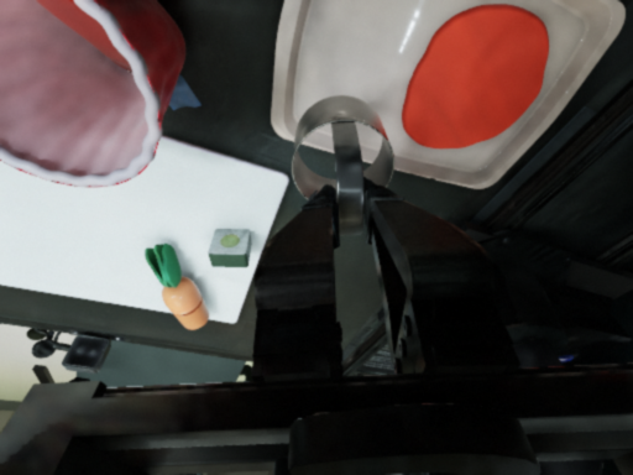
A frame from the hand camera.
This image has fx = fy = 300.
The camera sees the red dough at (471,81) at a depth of 22.2 centimetres.
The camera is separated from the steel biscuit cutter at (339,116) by 14.6 centimetres.
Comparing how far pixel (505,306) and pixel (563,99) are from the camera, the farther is pixel (505,306).
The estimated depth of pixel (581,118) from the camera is 25.4 centimetres.
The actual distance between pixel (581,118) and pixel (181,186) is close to 35.7 centimetres.
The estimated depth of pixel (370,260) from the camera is 37.3 centimetres.
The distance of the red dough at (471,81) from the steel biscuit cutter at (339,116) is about 14.0 centimetres.
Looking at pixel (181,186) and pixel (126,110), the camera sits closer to pixel (126,110).
